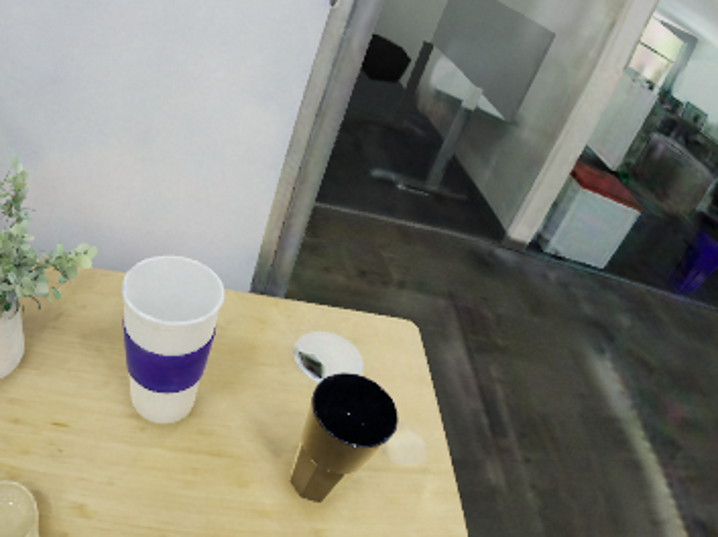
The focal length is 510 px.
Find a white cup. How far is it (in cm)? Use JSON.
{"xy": [169, 338], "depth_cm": 40.0}
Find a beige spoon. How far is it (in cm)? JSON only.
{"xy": [5, 515], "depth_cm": 37.3}
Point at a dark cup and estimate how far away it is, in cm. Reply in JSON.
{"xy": [352, 405], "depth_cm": 47.3}
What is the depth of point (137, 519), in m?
0.423
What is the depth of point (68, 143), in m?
0.553
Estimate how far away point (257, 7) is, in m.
0.480
